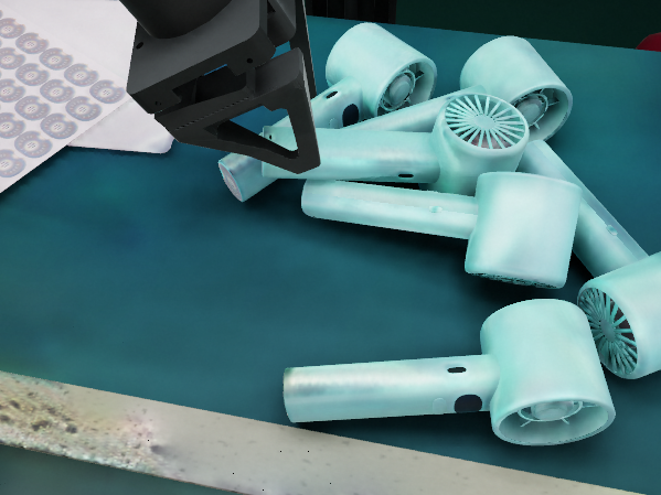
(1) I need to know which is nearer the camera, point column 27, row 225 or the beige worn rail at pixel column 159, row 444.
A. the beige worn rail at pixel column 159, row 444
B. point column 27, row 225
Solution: A
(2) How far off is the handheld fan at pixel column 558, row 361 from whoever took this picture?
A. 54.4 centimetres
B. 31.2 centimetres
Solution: B
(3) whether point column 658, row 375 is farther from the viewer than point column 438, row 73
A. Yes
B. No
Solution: B
